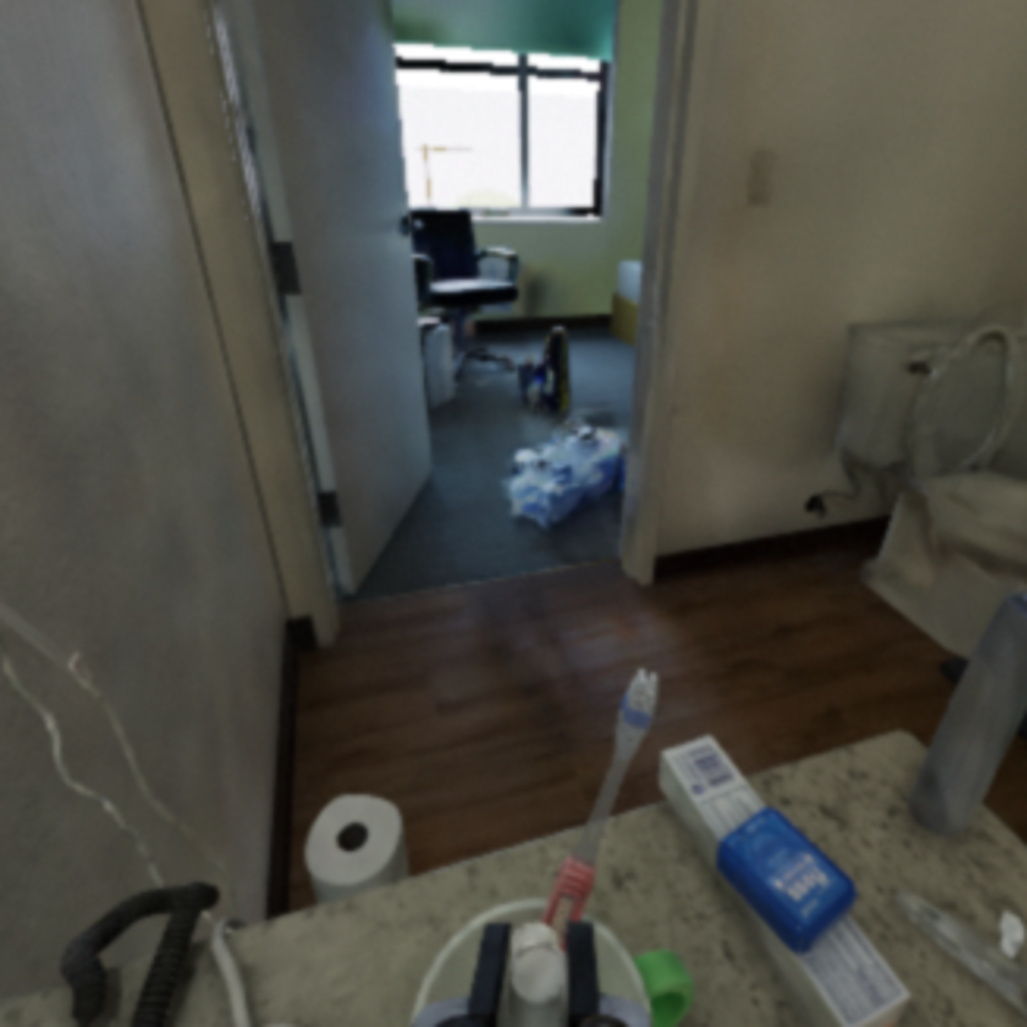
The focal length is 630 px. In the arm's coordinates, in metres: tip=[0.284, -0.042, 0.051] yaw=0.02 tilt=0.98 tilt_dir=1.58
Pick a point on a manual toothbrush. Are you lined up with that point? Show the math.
Manual toothbrush: at (557, 918)
Where the gripper would land if it went straight down: (540, 975)
Error right in the picture ≈ 0.006 m
Error up in the picture ≈ 0.032 m
Picture right, in the arm's axes = (cos(yaw), sin(yaw)) = (cos(0.02), sin(0.02)) = (1.000, 0.020)
Picture up, in the arm's axes = (-sin(yaw), cos(yaw)) = (-0.020, 1.000)
Move = error right × picture right + error up × picture up = 0.006 × (1.000, 0.020) + 0.032 × (-0.020, 1.000) = (0.005, 0.032) m
New position = tip + move = (0.284, -0.042) + (0.005, 0.032) = (0.289, -0.010) m
Length of the move = √(0.005² + 0.032²) = 0.032 m
Lined up (within 0.02 m)? 0.032 ≥ 0.02, so no
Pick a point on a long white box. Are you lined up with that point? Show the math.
Long white box: at (821, 987)
Where the gripper would land if it went straight down: (540, 975)
Error right in the picture ≈ 0.114 m
Error up in the picture ≈ 0.040 m
Picture right, in the arm's axes = (cos(yaw), sin(yaw)) = (cos(0.02), sin(0.02)) = (1.000, 0.020)
Picture up, in the arm's axes = (-sin(yaw), cos(yaw)) = (-0.020, 1.000)
Move = error right × picture right + error up × picture up = 0.114 × (1.000, 0.020) + 0.040 × (-0.020, 1.000) = (0.113, 0.042) m
New position = tip + move = (0.284, -0.042) + (0.113, 0.042) = (0.397, 0.000) m
Length of the move = √(0.113² + 0.042²) = 0.121 m
Lined up (within 0.02 m)? 0.121 ≥ 0.02, so no
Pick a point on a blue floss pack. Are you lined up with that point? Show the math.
Blue floss pack: at (818, 893)
Where the gripper would land if it went straight down: (540, 975)
Error right in the picture ≈ 0.119 m
Error up in the picture ≈ 0.068 m
Picture right, in the arm's axes = (cos(yaw), sin(yaw)) = (cos(0.02), sin(0.02)) = (1.000, 0.020)
Picture up, in the arm's axes = (-sin(yaw), cos(yaw)) = (-0.020, 1.000)
Move = error right × picture right + error up × picture up = 0.119 × (1.000, 0.020) + 0.068 × (-0.020, 1.000) = (0.118, 0.070) m
New position = tip + move = (0.284, -0.042) + (0.118, 0.070) = (0.402, 0.028) m
Length of the move = √(0.118² + 0.070²) = 0.137 m
Lined up (within 0.02 m)? 0.137 ≥ 0.02, so no
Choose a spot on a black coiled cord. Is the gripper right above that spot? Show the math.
Black coiled cord: at (183, 912)
Where the gripper would land if it went straight down: (540, 975)
Error right in the picture ≈ -0.164 m
Error up in the picture ≈ 0.068 m
Picture right, in the arm's axes = (cos(yaw), sin(yaw)) = (cos(0.02), sin(0.02)) = (1.000, 0.020)
Picture up, in the arm's axes = (-sin(yaw), cos(yaw)) = (-0.020, 1.000)
Move = error right × picture right + error up × picture up = -0.164 × (1.000, 0.020) + 0.068 × (-0.020, 1.000) = (-0.165, 0.065) m
New position = tip + move = (0.284, -0.042) + (-0.165, 0.065) = (0.119, 0.023) m
Length of the move = √((-0.165)² + 0.065²) = 0.177 m
Lined up (within 0.02 m)? 0.177 ≥ 0.02, so no
